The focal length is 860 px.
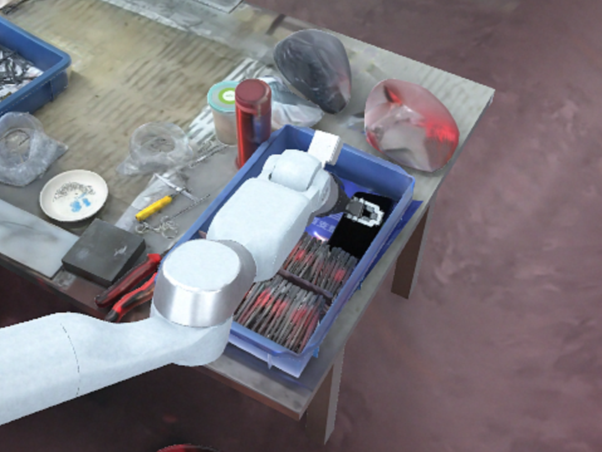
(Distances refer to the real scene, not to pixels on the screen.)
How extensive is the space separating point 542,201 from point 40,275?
1.490 metres

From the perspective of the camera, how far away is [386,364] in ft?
6.895

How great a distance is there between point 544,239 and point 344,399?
0.744 meters

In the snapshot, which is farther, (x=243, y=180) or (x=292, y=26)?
(x=292, y=26)

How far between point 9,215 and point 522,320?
129.0 centimetres

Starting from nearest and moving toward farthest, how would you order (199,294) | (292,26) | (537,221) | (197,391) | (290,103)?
(199,294) < (290,103) < (292,26) < (197,391) < (537,221)

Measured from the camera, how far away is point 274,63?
181.1 cm

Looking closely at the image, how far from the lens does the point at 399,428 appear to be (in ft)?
6.559

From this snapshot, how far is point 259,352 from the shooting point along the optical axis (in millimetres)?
1364

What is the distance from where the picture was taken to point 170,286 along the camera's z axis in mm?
911

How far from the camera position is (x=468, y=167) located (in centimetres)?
250.7

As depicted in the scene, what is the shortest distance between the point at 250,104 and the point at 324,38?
32.5cm

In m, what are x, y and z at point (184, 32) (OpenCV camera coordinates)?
(-0.253, -0.421, 1.867)

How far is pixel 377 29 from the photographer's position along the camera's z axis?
2.877 metres

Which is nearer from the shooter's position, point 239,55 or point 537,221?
point 239,55

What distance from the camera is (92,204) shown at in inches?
61.56

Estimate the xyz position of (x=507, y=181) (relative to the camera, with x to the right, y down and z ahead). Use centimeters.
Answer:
(59.2, -12.8, 247.8)

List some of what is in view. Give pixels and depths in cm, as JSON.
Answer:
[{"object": "clear plastic bag", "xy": [148, 137], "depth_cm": 163.9}, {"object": "blue bin", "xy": [373, 170], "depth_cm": 155.7}]
